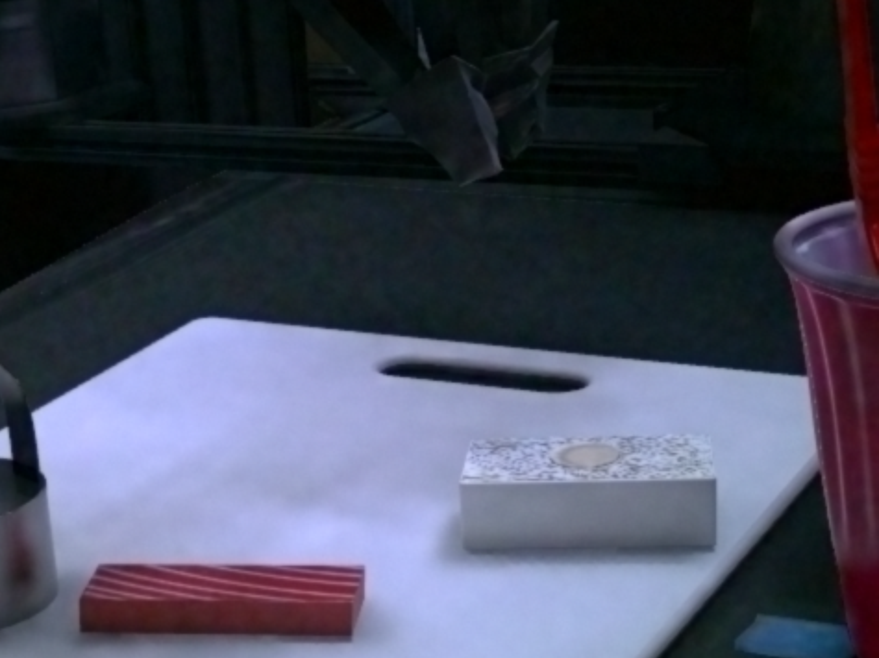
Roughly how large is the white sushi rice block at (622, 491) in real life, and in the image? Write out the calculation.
Real span ≈ 7.3 cm
Endpoints: (459, 494), (716, 490)
Apparent span = sqrt((716 - 459)^2 + (494 - 490)^2) = 257 px
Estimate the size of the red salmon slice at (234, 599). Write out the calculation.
Real span ≈ 7.9 cm
Endpoints: (79, 597), (362, 601)
Apparent span = sqrt((362 - 79)^2 + (601 - 597)^2) = 283 px
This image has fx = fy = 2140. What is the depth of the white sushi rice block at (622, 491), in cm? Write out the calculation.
Distance = focal length * real span / apparent span = 2140 * 7.3 / 257 = 60.8 cm
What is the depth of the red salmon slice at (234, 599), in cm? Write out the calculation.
Distance = focal length * real span / apparent span = 2140 * 7.9 / 283 = 59.7 cm
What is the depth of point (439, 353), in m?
0.806
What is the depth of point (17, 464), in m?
0.637
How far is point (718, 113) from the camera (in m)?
1.006
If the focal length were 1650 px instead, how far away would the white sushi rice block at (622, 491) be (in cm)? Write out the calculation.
Distance = focal length * real span / apparent span = 1650 * 7.3 / 257 = 46.9 cm
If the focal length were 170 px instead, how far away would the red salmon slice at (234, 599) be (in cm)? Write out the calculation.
Distance = focal length * real span / apparent span = 170 * 7.9 / 283 = 4.7 cm
